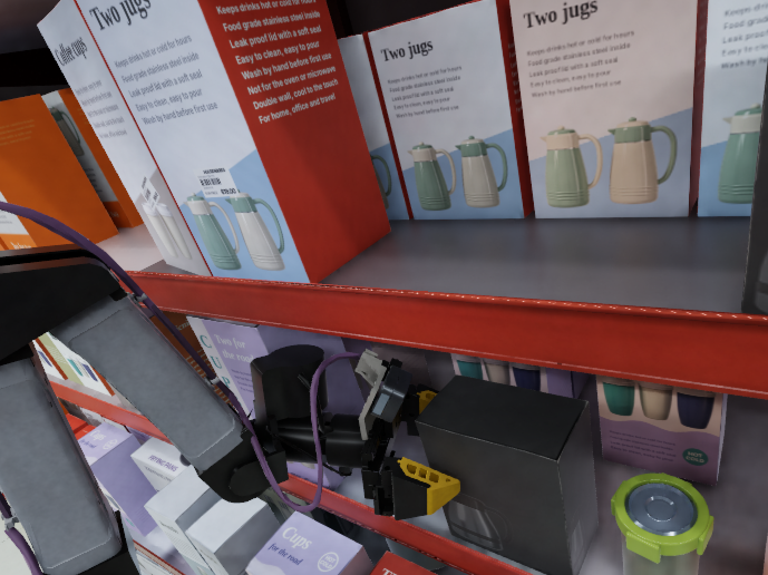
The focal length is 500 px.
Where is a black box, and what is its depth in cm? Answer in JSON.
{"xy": [537, 508], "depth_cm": 45.0}
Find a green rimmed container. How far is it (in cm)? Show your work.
Position in the image: (639, 506)
Opposite edges: (623, 555), (708, 541)
Apparent size = sqrt((708 - 623)^2 + (555 - 541)^2) = 86 px
True size: about 7.3 cm
Distance from the camera = focal length * true size / apparent size = 500 * 7.3 / 86 = 42.4 cm
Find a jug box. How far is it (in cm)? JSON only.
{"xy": [261, 83], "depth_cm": 38.7}
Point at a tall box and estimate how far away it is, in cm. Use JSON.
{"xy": [93, 80], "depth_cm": 46.2}
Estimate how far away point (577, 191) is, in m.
0.442
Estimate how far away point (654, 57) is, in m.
0.360
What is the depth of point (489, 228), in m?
0.484
